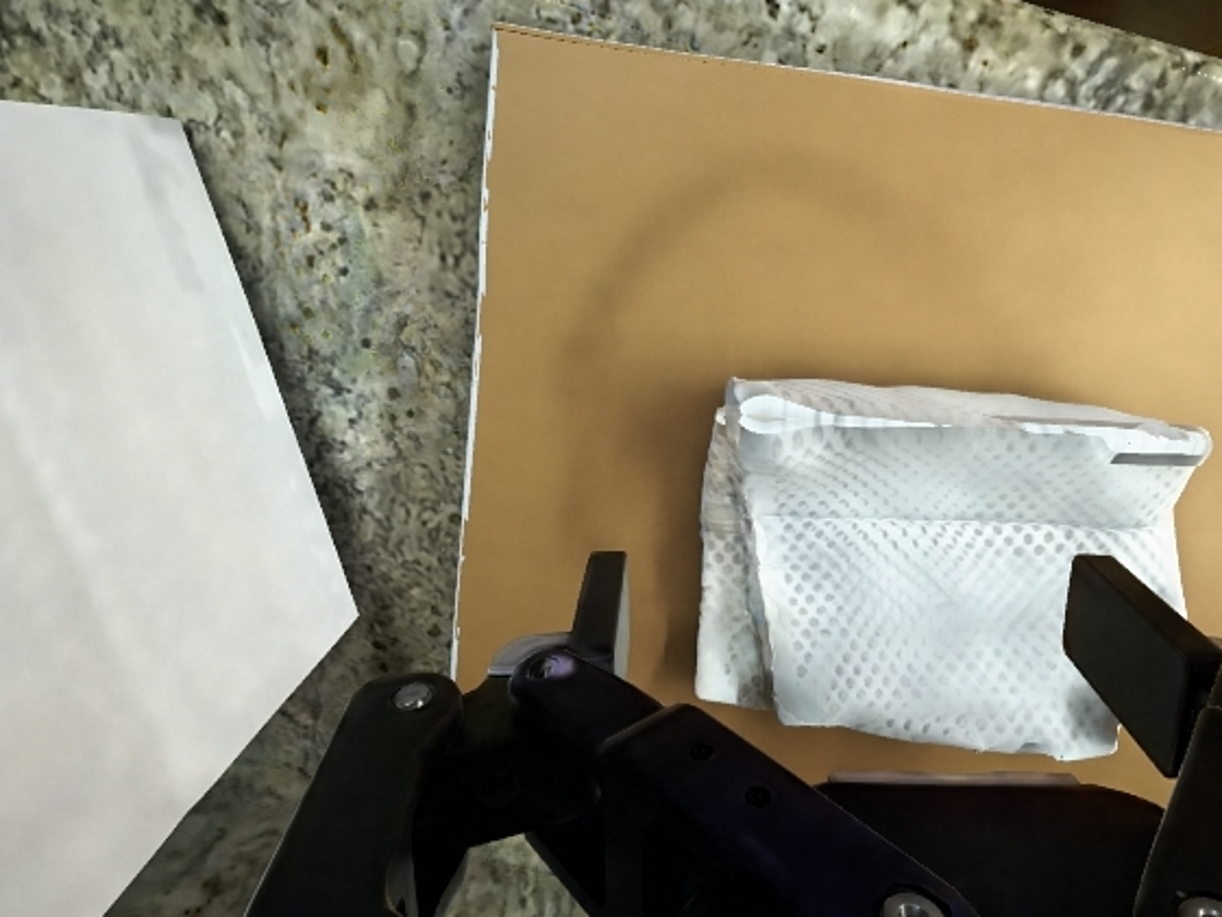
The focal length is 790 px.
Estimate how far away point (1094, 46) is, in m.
0.319
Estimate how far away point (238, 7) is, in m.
0.325
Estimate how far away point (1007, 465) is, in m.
0.281
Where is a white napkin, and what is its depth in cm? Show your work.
Position in the image: (898, 554)
Edges: (920, 742), (967, 392)
Apparent span = sqrt((967 - 920)^2 + (742 - 392)^2) = 353 px
True span ≈ 14.1 cm
Distance = focal length * true span / apparent span = 790 * 14.1 / 353 = 31.6 cm
